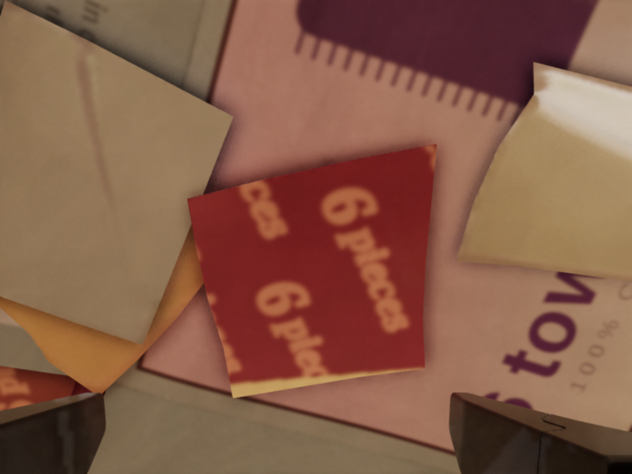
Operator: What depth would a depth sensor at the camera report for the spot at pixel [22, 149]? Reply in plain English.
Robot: From the viewpoint of this photo, the spot at pixel [22, 149] is 20.4 cm away.
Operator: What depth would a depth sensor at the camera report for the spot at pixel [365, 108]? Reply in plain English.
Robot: From the viewpoint of this photo, the spot at pixel [365, 108] is 20.7 cm away.
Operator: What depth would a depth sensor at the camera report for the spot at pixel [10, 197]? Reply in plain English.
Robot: From the viewpoint of this photo, the spot at pixel [10, 197] is 20.8 cm away.
